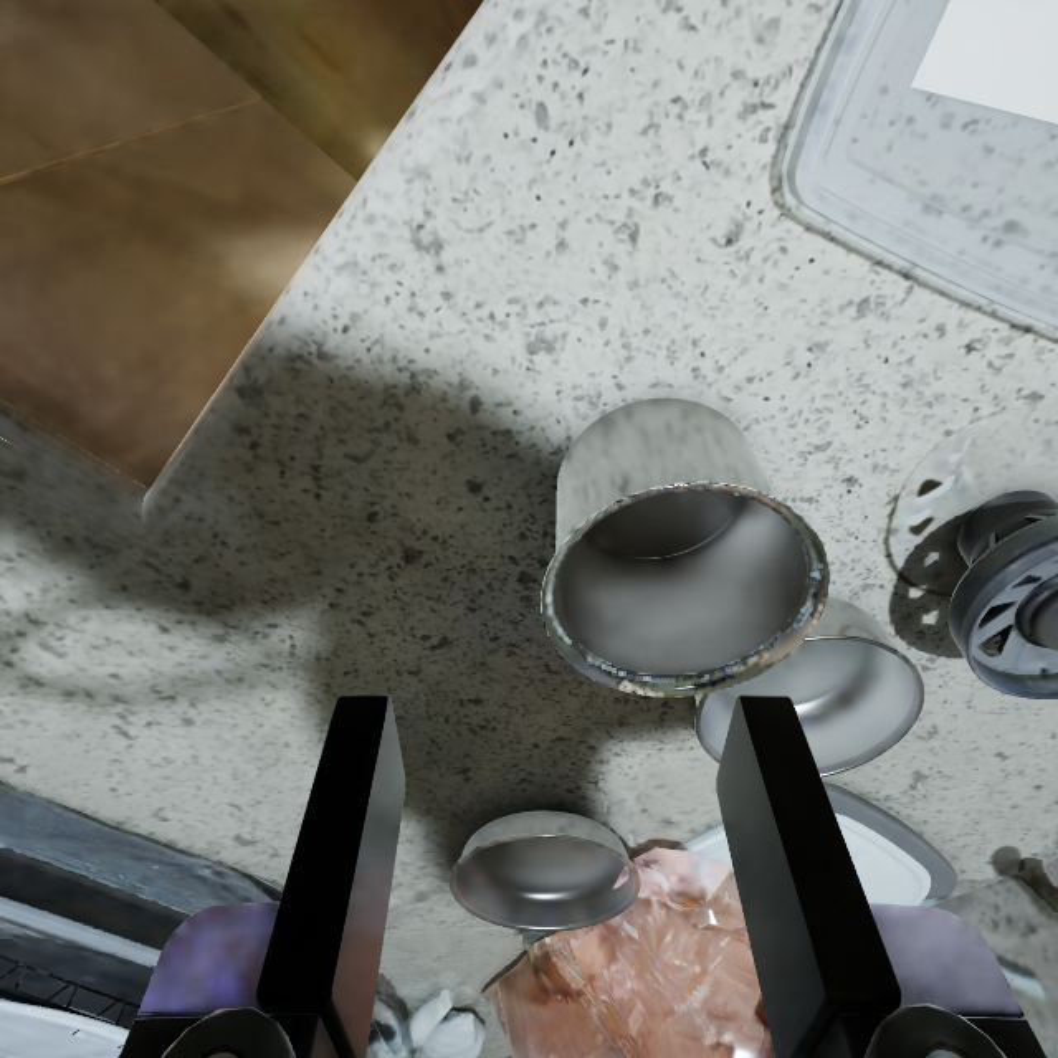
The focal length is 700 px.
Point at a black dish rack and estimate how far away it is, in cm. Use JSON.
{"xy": [30, 1000], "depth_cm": 47.1}
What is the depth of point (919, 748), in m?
0.433
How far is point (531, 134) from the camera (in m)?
0.239
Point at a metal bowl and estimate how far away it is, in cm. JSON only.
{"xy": [541, 888], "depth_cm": 53.9}
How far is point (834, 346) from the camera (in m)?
0.281
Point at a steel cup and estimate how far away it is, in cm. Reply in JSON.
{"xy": [633, 594], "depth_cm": 32.6}
